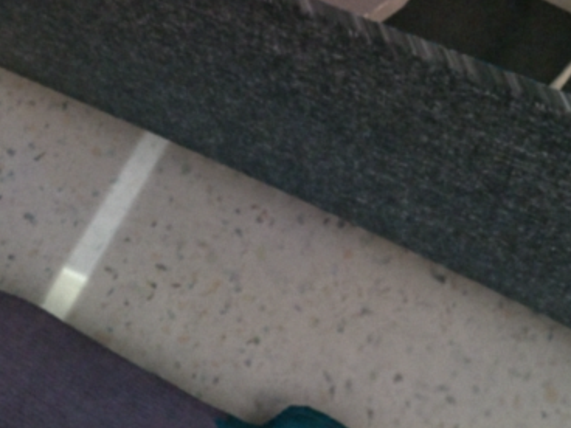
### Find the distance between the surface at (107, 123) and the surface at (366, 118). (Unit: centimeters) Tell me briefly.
Close to 12.5 cm.

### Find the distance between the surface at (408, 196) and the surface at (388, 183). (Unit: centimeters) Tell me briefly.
Close to 0.6 cm.

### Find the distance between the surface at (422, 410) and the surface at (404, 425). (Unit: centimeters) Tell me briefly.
Close to 0.7 cm.

